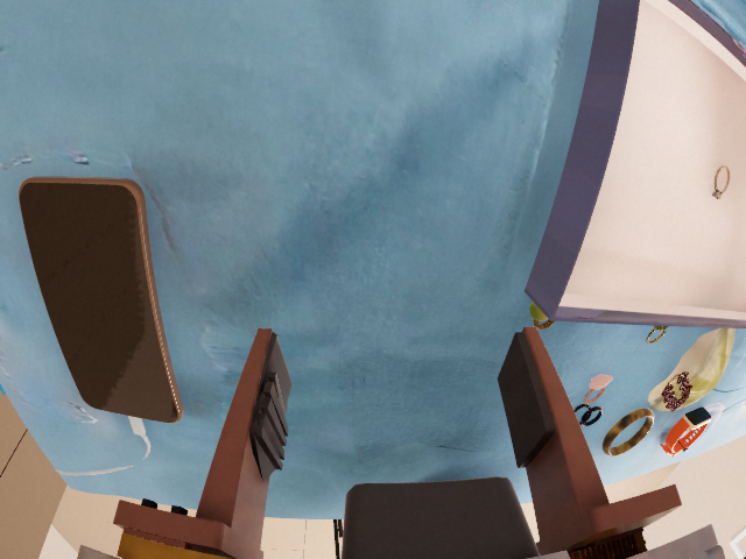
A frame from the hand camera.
Fingertip proximity: the mottled brown bangle seen at x=641, y=433 or the orange smart watch seen at x=702, y=417?
=> The mottled brown bangle.
How far across, left or right, is the black phone seen at x=115, y=276 from the jaws?
=> Left: 5.5 inches.
Tell me the distance from the camera to the dark red beaded bracelet seen at x=673, y=407.
=> 12.0 inches.
What depth does the camera see the black phone seen at x=115, y=276 at?
=> 6.5 inches.
closest to fingertips? pixel x=648, y=28 / pixel x=581, y=282
=> Pixel x=581, y=282.
The gripper tips — how far from pixel x=613, y=161?
=> 6.5 inches.
Check: the dark red beaded bracelet seen at x=673, y=407 lies to the left of the end effector? Answer yes or no.
=> No.
